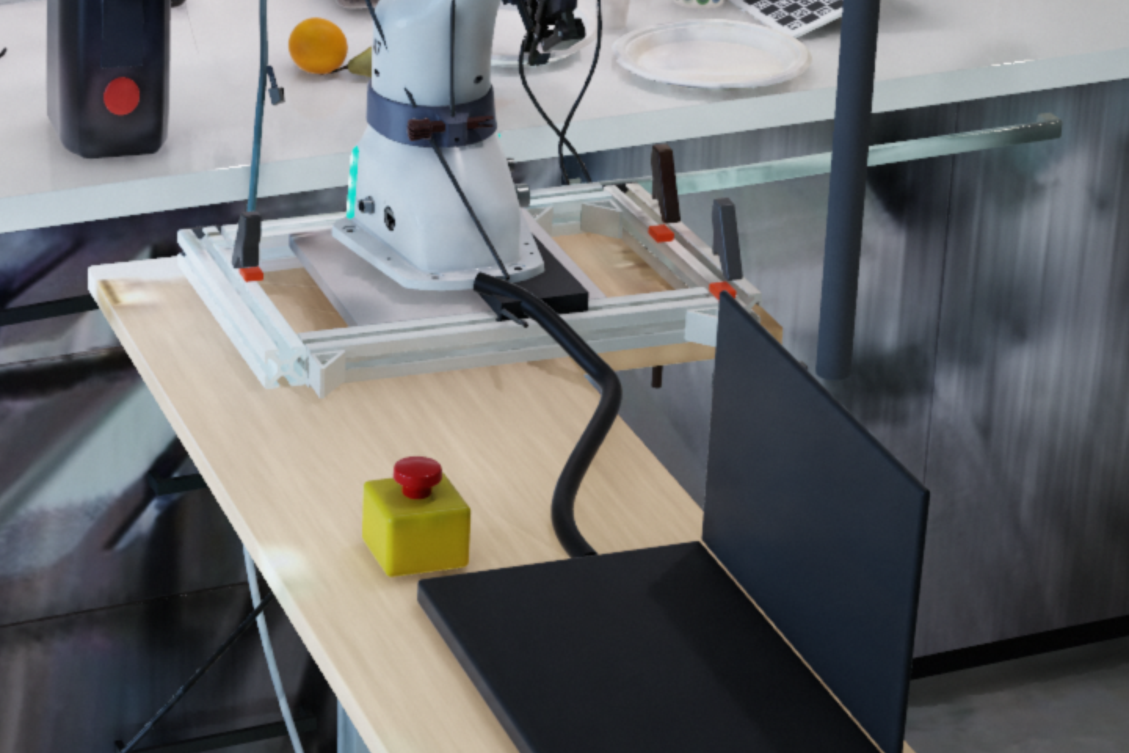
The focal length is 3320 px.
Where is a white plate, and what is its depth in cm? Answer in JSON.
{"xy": [665, 50], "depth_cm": 380.3}
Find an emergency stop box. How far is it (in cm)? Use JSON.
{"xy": [419, 493], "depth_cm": 263.1}
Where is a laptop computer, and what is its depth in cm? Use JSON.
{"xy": [841, 538], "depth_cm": 240.1}
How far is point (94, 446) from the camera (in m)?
3.549
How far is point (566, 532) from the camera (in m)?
2.673
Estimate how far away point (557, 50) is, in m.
3.505
